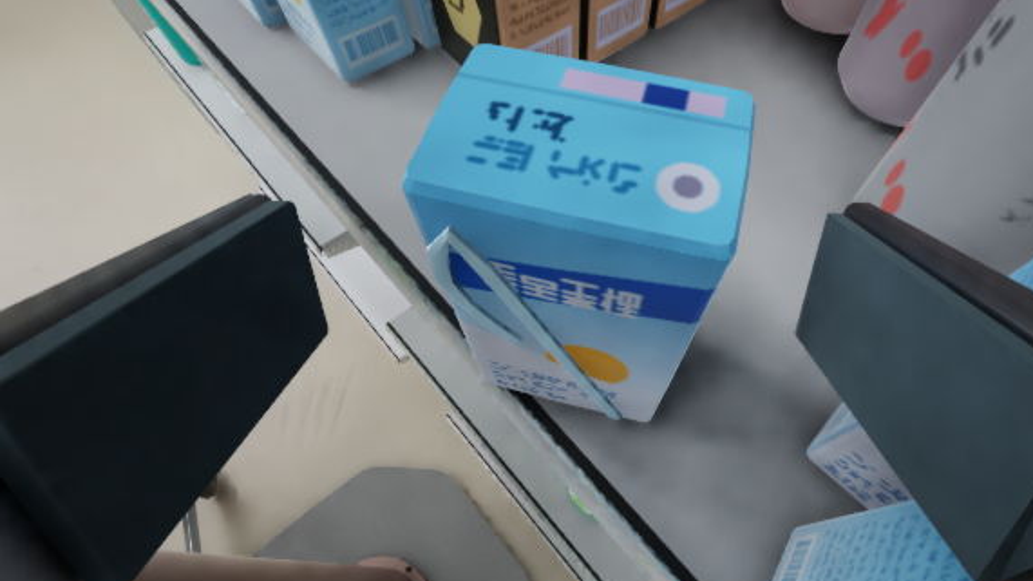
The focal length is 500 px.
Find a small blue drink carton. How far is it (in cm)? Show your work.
Pixel: (601, 185)
Opposite edges: (409, 203), (729, 264)
Size in the image = √((729 - 409)² + (264 - 203)²) = 326 px
Real size ≈ 4.9 cm
Distance from the camera = focal length · real size / size in the image = 500 · 4.9 / 326 = 7.5 cm
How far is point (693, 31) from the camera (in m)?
0.231
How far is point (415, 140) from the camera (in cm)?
19.7
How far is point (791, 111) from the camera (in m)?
0.208
